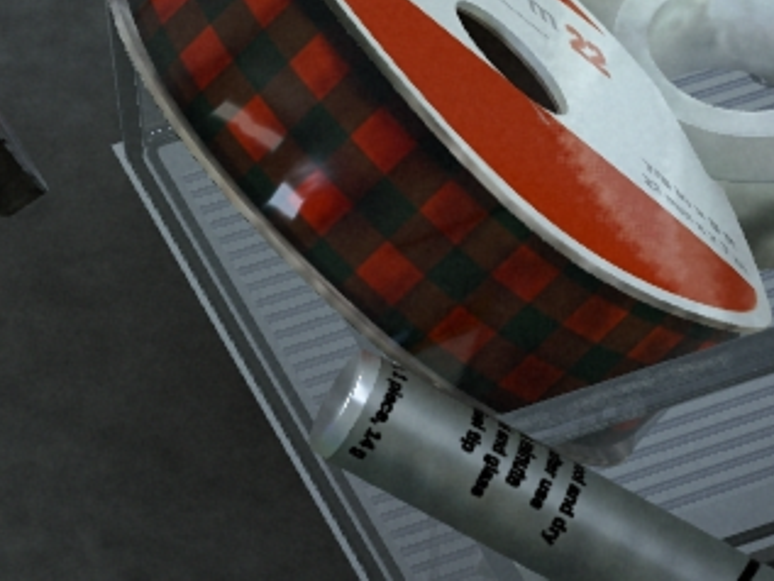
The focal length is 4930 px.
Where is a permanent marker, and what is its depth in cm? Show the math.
Position in the image: (577, 530)
Edges: (518, 563), (573, 460)
Size in the image = sqrt((573 - 518)^2 + (563 - 460)^2) = 117 px
Actual size ≈ 1.4 cm
Depth = focal length * actual size / size in the image = 4930 * 1.4 / 117 = 59.0 cm
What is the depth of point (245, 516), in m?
0.673
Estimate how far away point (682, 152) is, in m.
0.686
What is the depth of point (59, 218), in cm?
70.8
